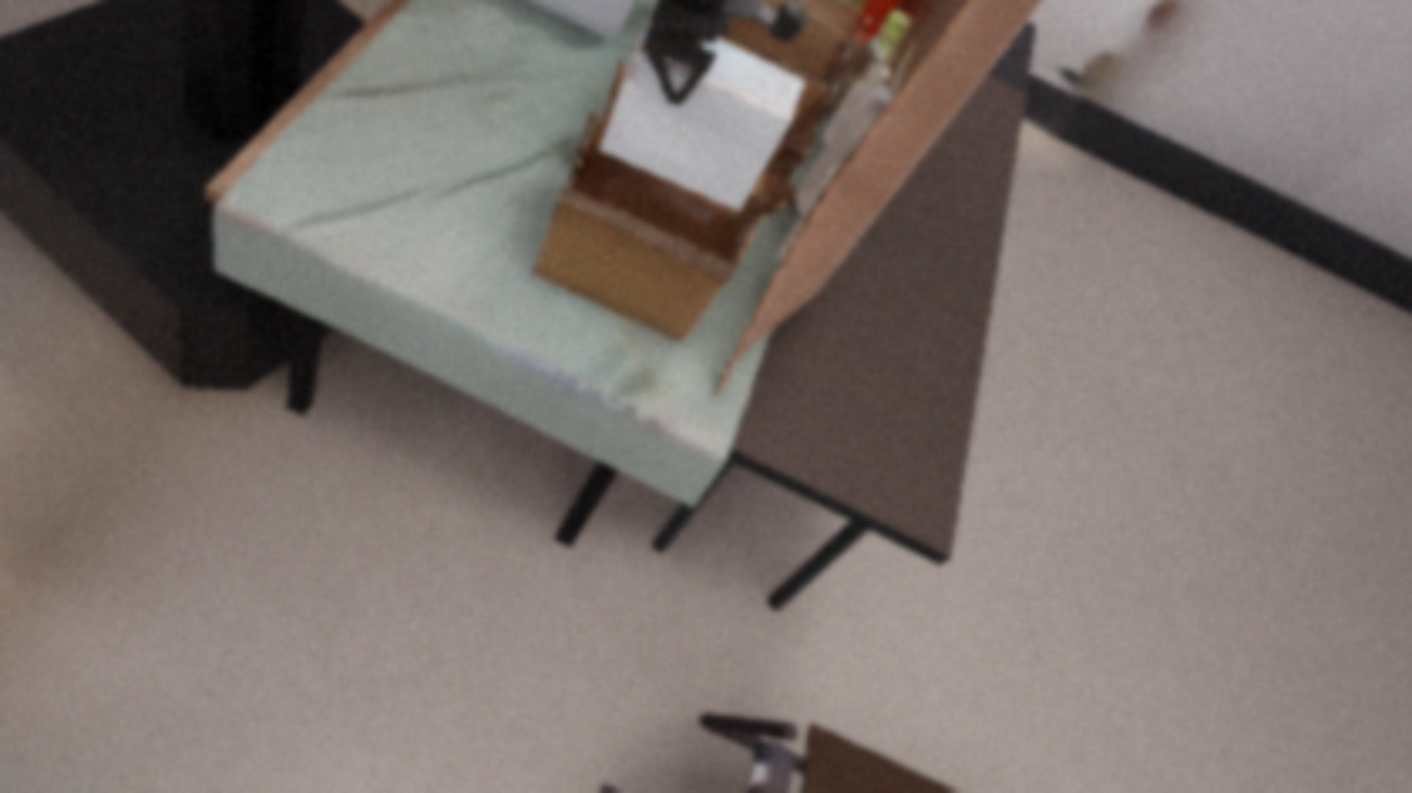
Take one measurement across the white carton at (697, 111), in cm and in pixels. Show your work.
Real size ≈ 16.5 cm
Endpoints: (625, 79), (776, 146)
Apparent size = sqrt((776 - 625)^2 + (146 - 79)^2) = 165 px
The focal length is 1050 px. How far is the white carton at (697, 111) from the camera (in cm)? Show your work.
Depth = focal length * real size / apparent size = 1050 * 16.5 / 165 = 105.0 cm
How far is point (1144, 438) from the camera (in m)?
2.20
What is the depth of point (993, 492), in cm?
198.3
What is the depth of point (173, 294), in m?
1.40
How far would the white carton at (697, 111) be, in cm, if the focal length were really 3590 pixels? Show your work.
Depth = focal length * real size / apparent size = 3590 * 16.5 / 165 = 359.0 cm
